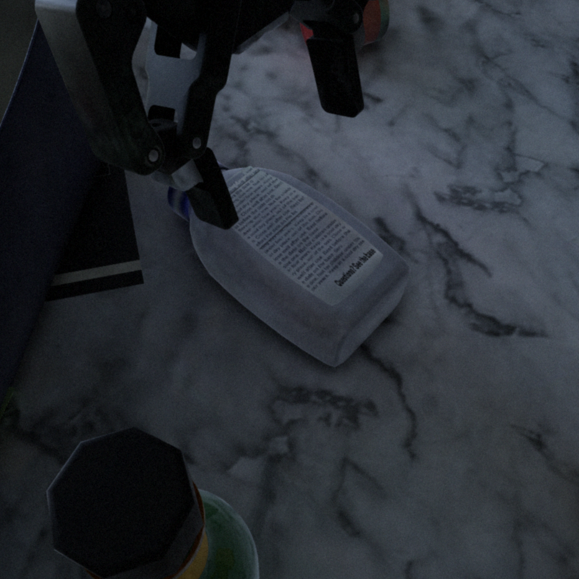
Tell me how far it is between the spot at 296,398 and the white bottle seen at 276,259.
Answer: 7.1 cm
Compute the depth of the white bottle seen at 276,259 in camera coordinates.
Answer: 30.3 cm
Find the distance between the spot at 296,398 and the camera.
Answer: 31.0 cm
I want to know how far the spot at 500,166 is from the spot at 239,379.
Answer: 22.3 cm
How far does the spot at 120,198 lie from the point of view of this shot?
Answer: 37.5 cm
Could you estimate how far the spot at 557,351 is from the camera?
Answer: 33.0 cm
